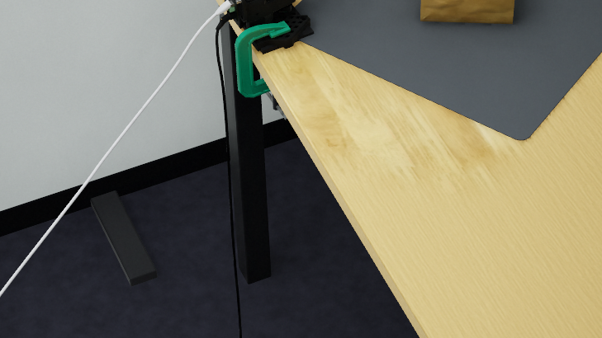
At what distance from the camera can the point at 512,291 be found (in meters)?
2.090

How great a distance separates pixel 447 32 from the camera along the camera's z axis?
2.399 metres

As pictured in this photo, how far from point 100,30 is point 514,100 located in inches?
34.82

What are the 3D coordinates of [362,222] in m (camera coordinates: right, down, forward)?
(0.076, 0.065, 2.170)

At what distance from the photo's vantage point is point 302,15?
2410 millimetres

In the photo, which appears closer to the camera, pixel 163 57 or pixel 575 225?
pixel 575 225

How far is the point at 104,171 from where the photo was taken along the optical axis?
316.2 cm

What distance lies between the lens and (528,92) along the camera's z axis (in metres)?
2.315

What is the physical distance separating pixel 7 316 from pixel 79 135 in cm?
33.6

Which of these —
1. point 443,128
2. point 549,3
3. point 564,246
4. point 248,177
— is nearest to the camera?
point 564,246

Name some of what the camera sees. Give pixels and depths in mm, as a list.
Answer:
- green clamp [245,41]: 2367 mm

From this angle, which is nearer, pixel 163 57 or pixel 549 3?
pixel 549 3

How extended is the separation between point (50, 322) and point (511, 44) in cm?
105.1

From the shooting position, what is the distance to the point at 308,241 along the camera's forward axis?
10.284ft

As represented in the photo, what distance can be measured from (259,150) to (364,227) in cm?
70.3

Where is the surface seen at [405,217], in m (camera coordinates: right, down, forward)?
(0.129, 0.059, 2.174)

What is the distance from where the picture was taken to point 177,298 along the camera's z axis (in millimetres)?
3054

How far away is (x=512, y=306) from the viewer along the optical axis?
207.4cm
